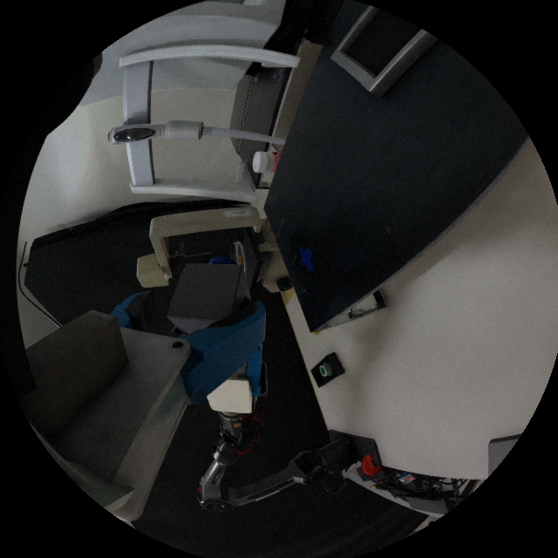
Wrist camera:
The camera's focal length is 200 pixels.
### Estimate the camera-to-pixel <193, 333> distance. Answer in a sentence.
The camera is separated from pixel <193, 333> by 11.0 centimeters.

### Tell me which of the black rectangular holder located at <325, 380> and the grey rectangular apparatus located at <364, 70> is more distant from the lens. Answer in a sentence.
Looking at the black rectangular holder located at <325, 380> and the grey rectangular apparatus located at <364, 70>, the one further back is the black rectangular holder.

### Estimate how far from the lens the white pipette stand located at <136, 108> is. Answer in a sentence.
From where the picture was taken, the white pipette stand located at <136, 108> is about 17.8 centimeters away.

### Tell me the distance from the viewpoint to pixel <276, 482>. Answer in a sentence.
The depth of pixel <276, 482> is 32.5 centimeters.

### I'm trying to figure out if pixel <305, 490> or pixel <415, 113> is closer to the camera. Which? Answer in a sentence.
Of pixel <305, 490> and pixel <415, 113>, nearest the camera position is pixel <415, 113>.

